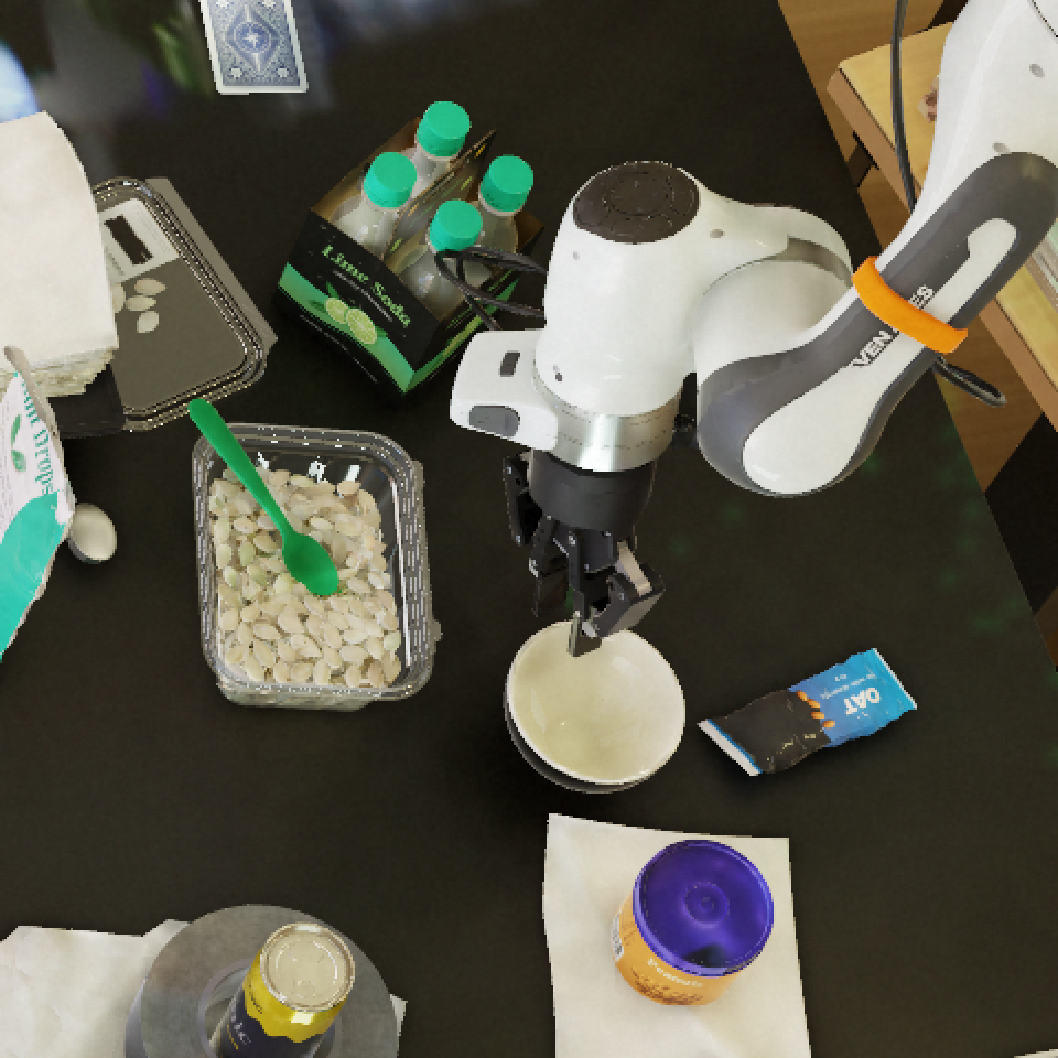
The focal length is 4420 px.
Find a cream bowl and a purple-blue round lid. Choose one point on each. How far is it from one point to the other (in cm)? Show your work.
Cream bowl: pixel (578, 704), depth ≈ 278.1 cm
Purple-blue round lid: pixel (710, 880), depth ≈ 267.7 cm
Offset across the image ≈ 13.0 cm
Depth offset = 278.1 - 267.7 = 10.4 cm
Straight-line distance = √(offset across the image² + depth offset²) = √(13.0² + 10.4²) = 16.6 cm
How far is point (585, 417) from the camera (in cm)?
255.0
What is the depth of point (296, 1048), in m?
2.53
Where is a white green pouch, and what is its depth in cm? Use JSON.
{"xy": [23, 488], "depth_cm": 259.4}
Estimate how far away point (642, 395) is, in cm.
254.1
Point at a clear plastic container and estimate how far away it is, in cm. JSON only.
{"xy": [391, 490], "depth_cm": 278.3}
